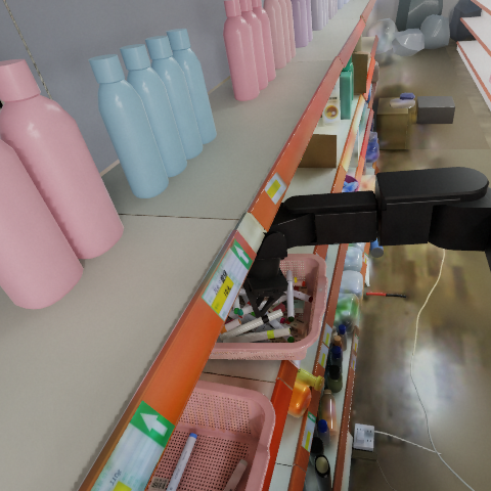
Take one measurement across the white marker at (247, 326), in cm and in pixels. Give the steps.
Actual size ≈ 13.0 cm
Endpoints: (220, 338), (281, 312)
Size in the image = √((281 - 220)² + (338 - 312)²) = 66 px
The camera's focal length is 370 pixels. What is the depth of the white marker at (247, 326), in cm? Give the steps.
Depth = focal length · actual size / size in the image = 370 · 13.0 / 66 = 72.9 cm
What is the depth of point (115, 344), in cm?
33.8
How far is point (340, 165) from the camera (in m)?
1.379
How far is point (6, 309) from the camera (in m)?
0.388
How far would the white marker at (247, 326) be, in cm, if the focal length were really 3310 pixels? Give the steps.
Depth = focal length · actual size / size in the image = 3310 · 13.0 / 66 = 652.0 cm
